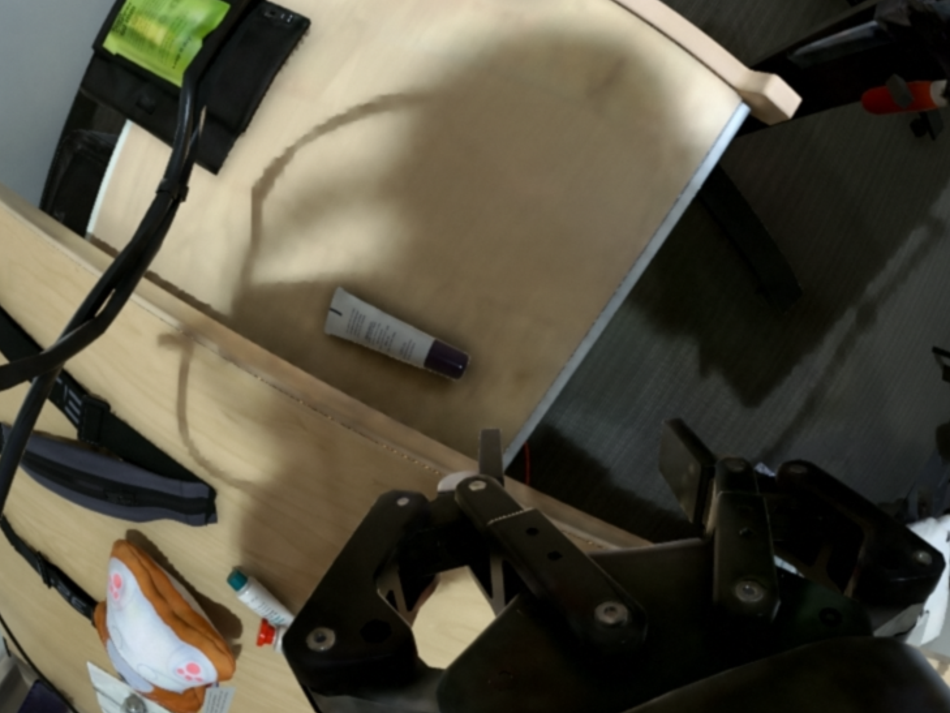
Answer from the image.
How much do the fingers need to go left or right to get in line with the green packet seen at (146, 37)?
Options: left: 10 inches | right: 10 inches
left: 10 inches

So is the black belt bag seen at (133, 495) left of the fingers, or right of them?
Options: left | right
left

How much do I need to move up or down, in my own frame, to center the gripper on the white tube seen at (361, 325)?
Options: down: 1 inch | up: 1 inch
up: 1 inch

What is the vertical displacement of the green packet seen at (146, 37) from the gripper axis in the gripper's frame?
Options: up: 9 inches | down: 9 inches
up: 9 inches

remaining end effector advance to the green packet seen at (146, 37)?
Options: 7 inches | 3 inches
3 inches

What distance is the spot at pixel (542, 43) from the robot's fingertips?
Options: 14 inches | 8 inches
8 inches

